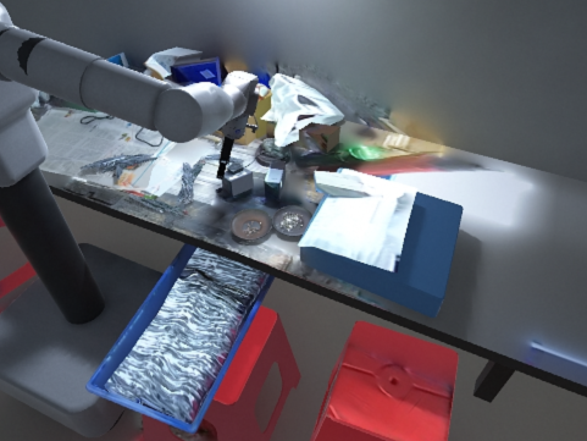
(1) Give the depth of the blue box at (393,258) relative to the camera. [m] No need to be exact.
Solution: 1.1 m
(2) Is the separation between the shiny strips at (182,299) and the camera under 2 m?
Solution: yep
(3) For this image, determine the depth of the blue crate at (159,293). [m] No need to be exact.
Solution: 1.2 m
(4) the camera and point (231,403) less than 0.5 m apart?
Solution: nope
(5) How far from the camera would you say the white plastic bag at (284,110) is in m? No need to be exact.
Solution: 1.5 m
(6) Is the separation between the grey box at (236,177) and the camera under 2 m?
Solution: yep
